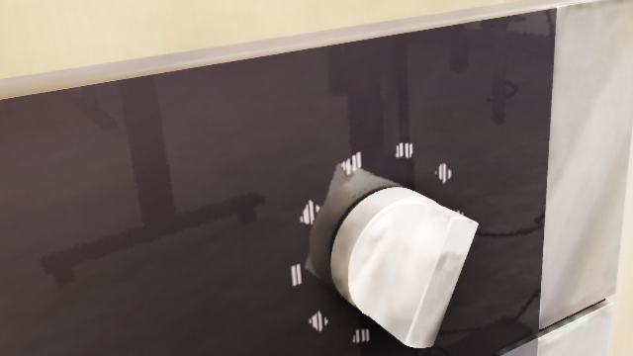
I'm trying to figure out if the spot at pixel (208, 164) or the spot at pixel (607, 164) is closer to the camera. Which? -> the spot at pixel (208, 164)
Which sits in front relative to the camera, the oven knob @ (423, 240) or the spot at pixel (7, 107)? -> the spot at pixel (7, 107)
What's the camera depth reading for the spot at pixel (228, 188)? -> 161 millimeters
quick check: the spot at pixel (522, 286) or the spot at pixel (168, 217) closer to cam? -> the spot at pixel (168, 217)
